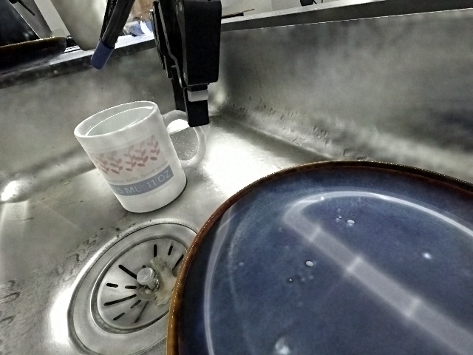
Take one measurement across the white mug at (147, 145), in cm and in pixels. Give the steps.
Real span ≈ 12.0 cm
Edge pixels: (120, 105), (180, 195)
Apparent span = sqrt((180 - 120)^2 + (195 - 105)^2) = 108 px
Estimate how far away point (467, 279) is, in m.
0.125
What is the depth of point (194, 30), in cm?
15.8
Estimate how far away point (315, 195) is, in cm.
19.8
